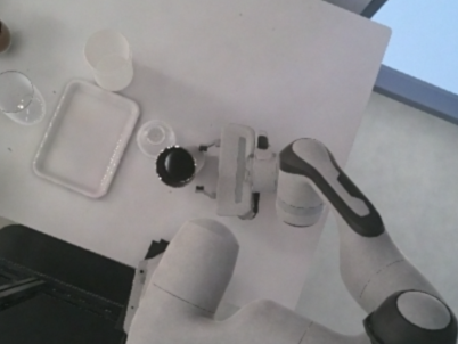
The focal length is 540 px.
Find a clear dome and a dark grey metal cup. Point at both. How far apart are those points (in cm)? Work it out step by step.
Clear dome: at (141, 144), depth: about 117.8 cm
Dark grey metal cup: at (170, 161), depth: about 112.8 cm
Gap across the image: about 7.7 cm
Depth gap = 117.8 - 112.8 = 5.0 cm
Total distance = sqrt(gap across the image^2 + depth gap^2) = sqrt(7.7^2 + 5.0^2) = 9.2 cm
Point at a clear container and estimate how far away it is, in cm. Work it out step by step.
Location: (27, 101)
Edges: (4, 112), (32, 83)
Apparent size = sqrt((32 - 4)^2 + (112 - 83)^2) = 40 px
Physical size: about 8.8 cm
Depth = focal length * physical size / apparent size = 540 * 8.8 / 40 = 118.8 cm
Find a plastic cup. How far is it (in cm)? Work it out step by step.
Location: (104, 51)
Edges: (84, 61), (132, 58)
Apparent size = sqrt((132 - 84)^2 + (61 - 58)^2) = 48 px
Physical size: about 9.7 cm
Depth = focal length * physical size / apparent size = 540 * 9.7 / 48 = 109.1 cm
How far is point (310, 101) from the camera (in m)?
1.256
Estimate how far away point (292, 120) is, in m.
1.249
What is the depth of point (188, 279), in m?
0.775
